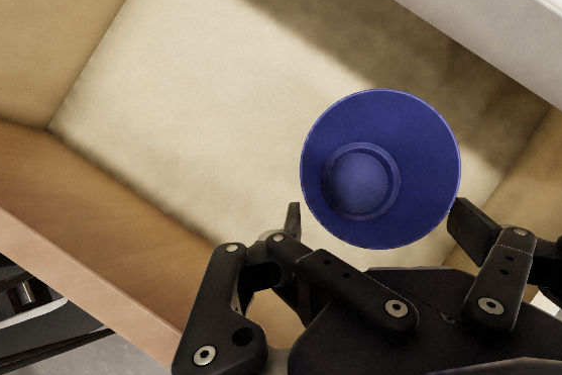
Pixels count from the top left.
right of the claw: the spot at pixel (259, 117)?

no

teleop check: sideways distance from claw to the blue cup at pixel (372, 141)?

right by 5 millimeters

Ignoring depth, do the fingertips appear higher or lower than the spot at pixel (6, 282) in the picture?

higher

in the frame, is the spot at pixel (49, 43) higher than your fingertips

yes

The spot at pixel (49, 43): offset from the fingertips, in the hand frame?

left by 246 millimeters, up by 94 millimeters and forward by 95 millimeters

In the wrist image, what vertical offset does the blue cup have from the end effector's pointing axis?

up by 32 millimeters

